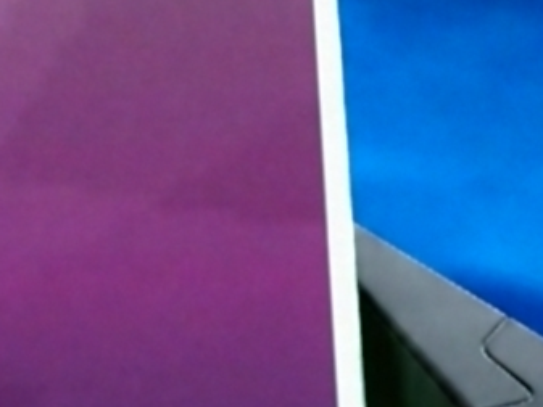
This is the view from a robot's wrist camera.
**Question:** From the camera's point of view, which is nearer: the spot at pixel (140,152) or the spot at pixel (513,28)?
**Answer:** The spot at pixel (140,152).

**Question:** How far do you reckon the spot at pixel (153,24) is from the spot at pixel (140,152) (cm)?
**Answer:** 1.3 centimetres.

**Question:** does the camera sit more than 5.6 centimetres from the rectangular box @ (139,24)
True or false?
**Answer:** True.

